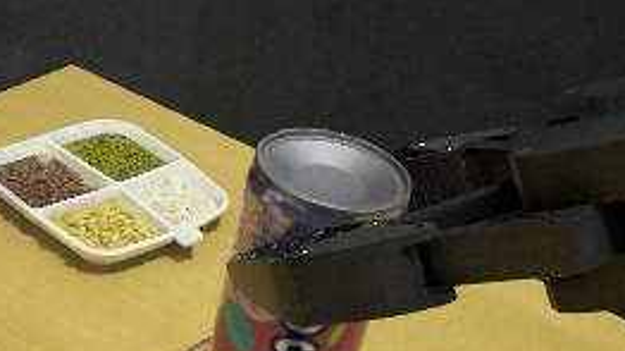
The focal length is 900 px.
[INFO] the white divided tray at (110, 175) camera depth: 73.8 centimeters
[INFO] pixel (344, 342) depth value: 36.4 centimeters
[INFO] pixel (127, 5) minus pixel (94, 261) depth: 50.1 centimeters
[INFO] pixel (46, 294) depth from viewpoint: 61.8 centimeters
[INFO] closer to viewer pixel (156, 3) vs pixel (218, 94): Pixel (156, 3)
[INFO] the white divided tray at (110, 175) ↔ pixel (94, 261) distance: 10.8 centimeters
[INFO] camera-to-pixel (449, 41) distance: 130.7 centimeters
